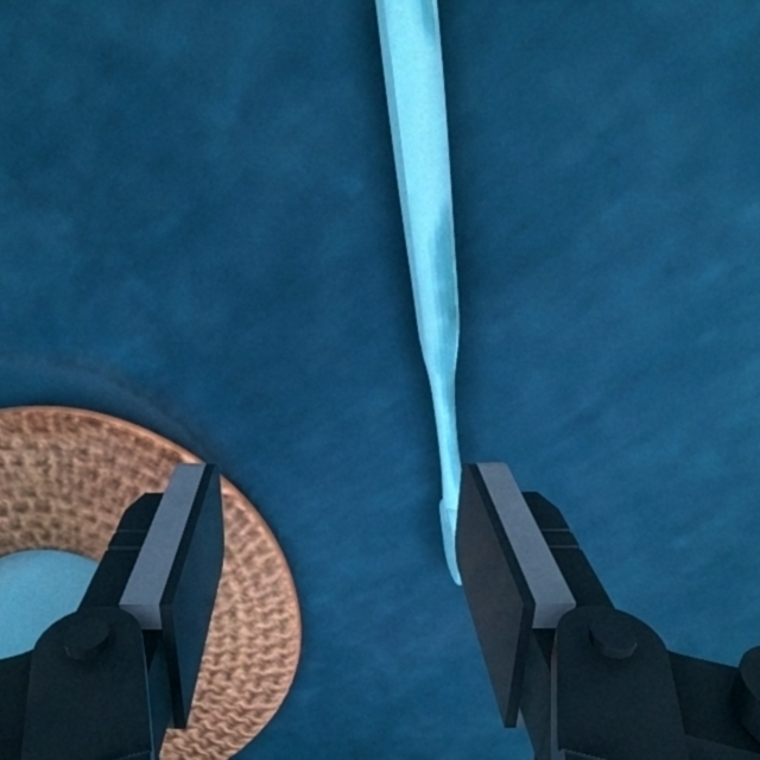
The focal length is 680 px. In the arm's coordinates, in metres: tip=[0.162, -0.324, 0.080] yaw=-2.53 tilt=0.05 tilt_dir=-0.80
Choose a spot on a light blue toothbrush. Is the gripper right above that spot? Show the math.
Light blue toothbrush: at (434, 306)
Where the gripper would land: (335, 361)
Offset right in the image ≈ 0.025 m
Offset up in the image ≈ 0.019 m
Image right, in the arm's axes = (cos(yaw), sin(yaw)) = (cos(-2.53), sin(-2.53)) = (-0.819, -0.574)
Image up, in the arm's axes = (-sin(yaw), cos(yaw)) = (0.574, -0.819)
Move = offset right * image right + offset up * image up = 0.025 * (-0.819, -0.574) + 0.019 * (0.574, -0.819) = (-0.010, -0.030) m
Target = tip + move = (0.162, -0.324) + (-0.010, -0.030) = (0.152, -0.354) m
Distance to move = sqrt((-0.010)^2 + (-0.030)^2) = 0.032 m
Lined up (within 0.02 m)? 0.032 >= 0.02, so no
